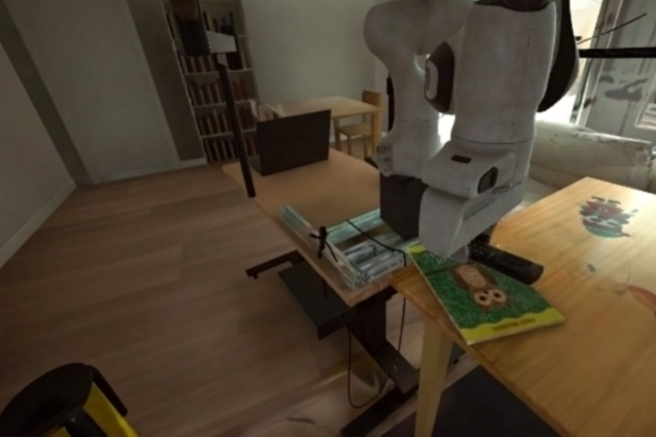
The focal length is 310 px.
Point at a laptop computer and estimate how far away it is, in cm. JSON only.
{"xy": [275, 142], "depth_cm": 135.1}
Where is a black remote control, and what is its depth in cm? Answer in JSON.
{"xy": [527, 276], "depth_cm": 36.0}
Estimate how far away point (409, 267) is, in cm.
47.7
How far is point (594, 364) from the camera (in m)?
0.322
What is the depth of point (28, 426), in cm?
26.4
